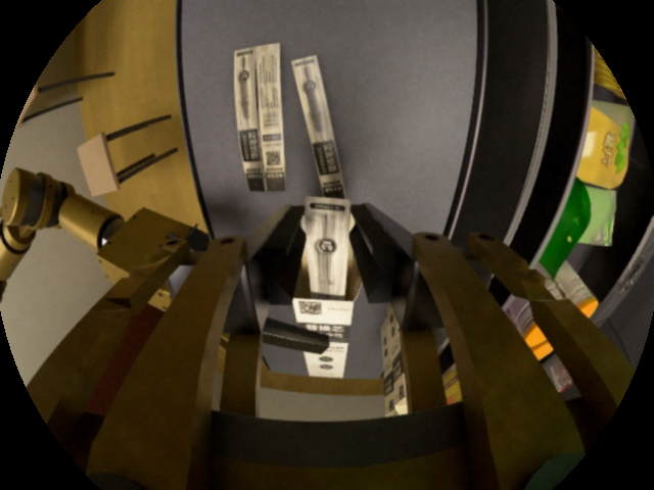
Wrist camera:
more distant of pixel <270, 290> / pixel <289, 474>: Pixel <270, 290>
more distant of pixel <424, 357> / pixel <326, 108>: Pixel <326, 108>
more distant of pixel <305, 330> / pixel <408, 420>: Pixel <305, 330>
